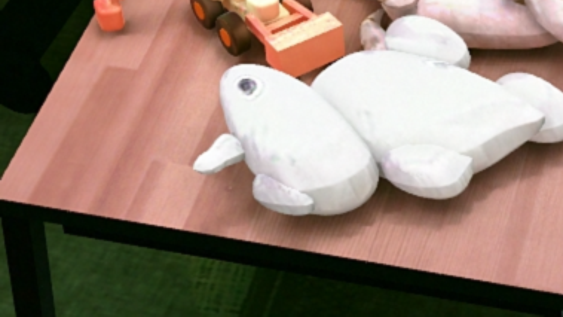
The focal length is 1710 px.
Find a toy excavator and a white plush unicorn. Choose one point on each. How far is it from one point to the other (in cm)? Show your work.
Toy excavator: at (315, 40), depth ≈ 128.2 cm
White plush unicorn: at (385, 118), depth ≈ 117.8 cm
Offset in the image plane ≈ 7.6 cm
Depth offset = 128.2 - 117.8 = 10.4 cm
Total distance = √(offset in the image plane² + depth offset²) = √(7.6² + 10.4²) = 12.9 cm
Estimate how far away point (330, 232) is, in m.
1.174
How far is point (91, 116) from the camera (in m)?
1.267
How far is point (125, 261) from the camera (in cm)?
177.6
